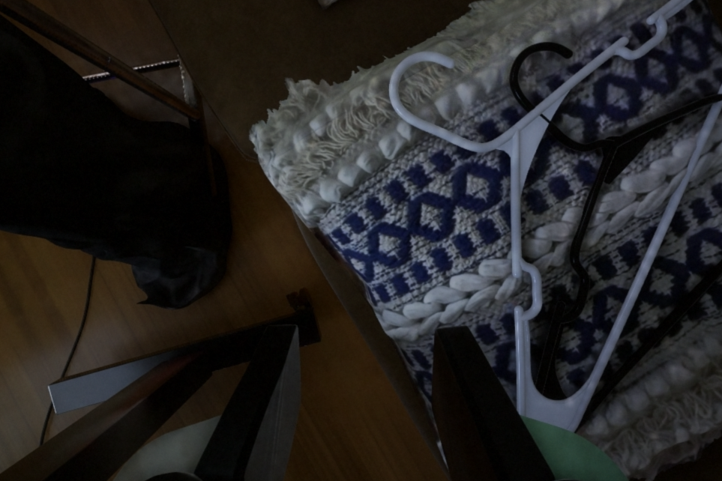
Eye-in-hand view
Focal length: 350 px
Range to pixel x=434, y=450 (metres)?
Answer:
0.434 m
distance from camera to the white coat hanger at pixel x=533, y=403 (metres)?
Answer:
0.262 m
How far must I translate sideways so my jaws align with the white coat hanger at pixel x=533, y=403 (metres)?
Answer:
0.128 m to the right
